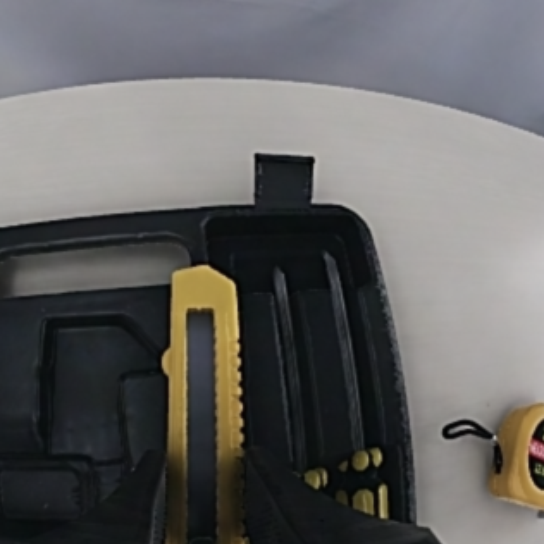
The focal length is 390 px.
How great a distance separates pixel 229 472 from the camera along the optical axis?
106 millimetres

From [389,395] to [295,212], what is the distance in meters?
0.091

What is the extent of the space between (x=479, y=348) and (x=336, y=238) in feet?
0.351

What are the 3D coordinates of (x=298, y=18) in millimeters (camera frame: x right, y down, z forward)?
(56, -344, 466)

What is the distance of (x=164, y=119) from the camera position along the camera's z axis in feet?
0.732

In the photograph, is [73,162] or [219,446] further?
[73,162]

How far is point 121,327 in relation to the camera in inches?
6.06

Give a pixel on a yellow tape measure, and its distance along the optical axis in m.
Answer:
[520,463], 0.165 m

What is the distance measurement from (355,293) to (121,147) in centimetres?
15.0

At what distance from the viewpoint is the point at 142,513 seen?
6.3 centimetres

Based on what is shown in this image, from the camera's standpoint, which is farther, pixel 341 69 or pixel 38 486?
pixel 341 69

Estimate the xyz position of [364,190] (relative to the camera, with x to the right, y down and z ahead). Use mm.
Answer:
(57, -49, 233)

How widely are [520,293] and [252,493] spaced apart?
22.9 centimetres

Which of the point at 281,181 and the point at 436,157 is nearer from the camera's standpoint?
the point at 281,181

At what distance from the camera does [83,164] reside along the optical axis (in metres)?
0.199

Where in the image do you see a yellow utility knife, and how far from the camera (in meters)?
[216,391], 0.120 meters

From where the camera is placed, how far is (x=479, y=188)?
0.264 m

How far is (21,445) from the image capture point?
120 millimetres

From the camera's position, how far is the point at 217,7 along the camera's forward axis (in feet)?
1.432
